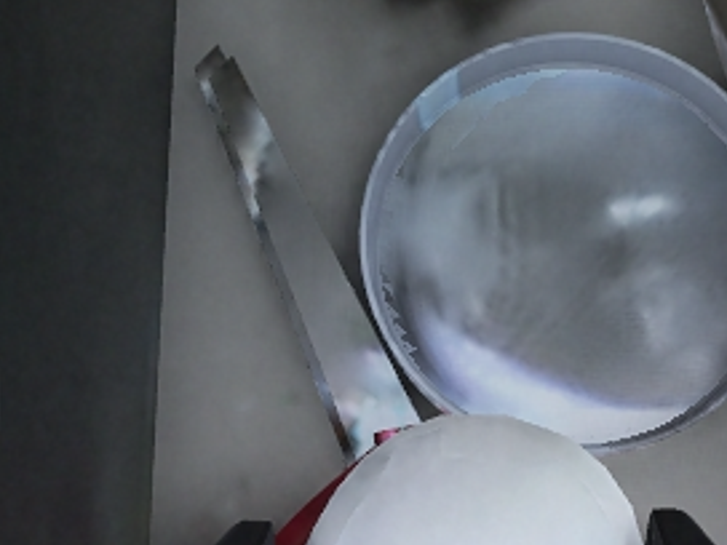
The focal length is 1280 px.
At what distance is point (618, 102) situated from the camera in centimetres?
21.7

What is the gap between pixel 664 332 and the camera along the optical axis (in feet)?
0.682

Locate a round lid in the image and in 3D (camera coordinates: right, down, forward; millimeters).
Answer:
[573, 311], at (35, 6, 210)

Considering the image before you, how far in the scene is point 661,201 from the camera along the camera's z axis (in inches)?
8.38

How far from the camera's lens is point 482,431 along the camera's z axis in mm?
108

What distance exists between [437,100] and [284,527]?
0.241 feet

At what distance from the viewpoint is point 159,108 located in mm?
219

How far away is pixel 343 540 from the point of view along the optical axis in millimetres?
105

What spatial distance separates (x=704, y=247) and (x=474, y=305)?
0.131ft

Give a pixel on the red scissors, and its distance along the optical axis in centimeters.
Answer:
(306,257), 21.2 centimeters

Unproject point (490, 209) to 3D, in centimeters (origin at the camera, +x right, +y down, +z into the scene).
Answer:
(2.1, -1.1, 21.5)

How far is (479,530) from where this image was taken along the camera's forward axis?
0.101m

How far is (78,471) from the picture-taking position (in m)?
0.182

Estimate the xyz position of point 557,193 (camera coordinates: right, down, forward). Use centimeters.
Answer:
(3.3, -1.3, 21.5)
